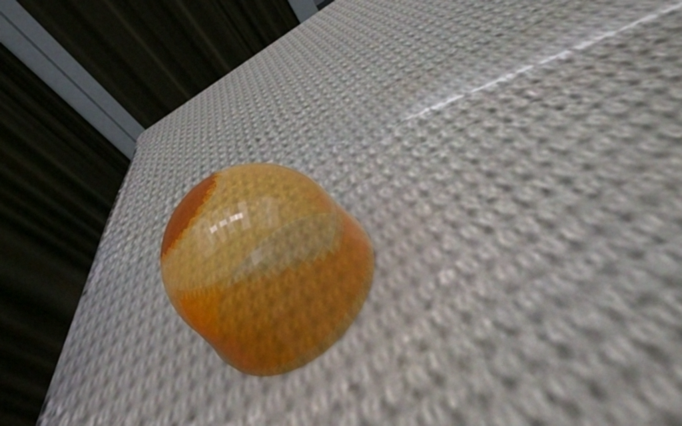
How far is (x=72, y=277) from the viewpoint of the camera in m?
0.43

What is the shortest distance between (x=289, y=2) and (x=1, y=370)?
97.4 centimetres

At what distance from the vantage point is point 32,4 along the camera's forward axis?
0.61m

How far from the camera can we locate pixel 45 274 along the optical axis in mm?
397

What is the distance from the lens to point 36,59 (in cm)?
60.7

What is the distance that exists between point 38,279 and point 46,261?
29 mm

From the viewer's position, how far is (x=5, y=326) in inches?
12.87

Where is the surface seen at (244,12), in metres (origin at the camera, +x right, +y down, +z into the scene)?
(-0.228, -0.472, 0.900)

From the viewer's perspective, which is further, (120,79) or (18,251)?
(120,79)

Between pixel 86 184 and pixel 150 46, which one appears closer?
pixel 86 184

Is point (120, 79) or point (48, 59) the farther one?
point (120, 79)

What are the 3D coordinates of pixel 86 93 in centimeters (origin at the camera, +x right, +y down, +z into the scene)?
(-44.1, -20.7, 66.3)

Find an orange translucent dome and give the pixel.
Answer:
(265, 285)

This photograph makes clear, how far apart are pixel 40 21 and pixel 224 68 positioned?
337mm

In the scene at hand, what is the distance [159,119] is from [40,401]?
0.58 meters

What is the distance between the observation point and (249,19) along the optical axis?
0.91 m

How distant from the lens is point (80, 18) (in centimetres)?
65.5

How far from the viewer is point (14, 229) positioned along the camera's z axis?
0.40 m
